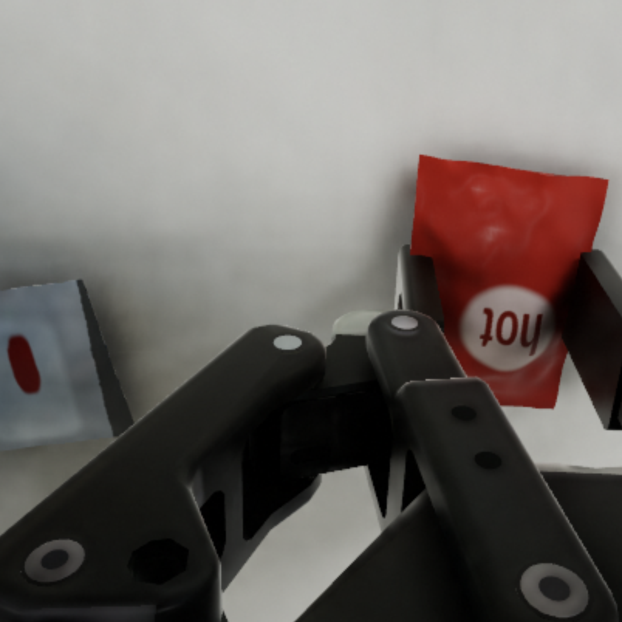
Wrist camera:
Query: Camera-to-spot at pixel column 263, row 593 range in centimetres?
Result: 26.0 cm
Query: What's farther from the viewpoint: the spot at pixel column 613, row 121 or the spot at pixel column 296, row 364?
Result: the spot at pixel column 613, row 121
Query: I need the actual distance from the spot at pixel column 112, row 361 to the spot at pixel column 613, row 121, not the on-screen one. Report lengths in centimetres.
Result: 13.0 cm
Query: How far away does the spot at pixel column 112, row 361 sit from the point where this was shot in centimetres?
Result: 19.5 cm
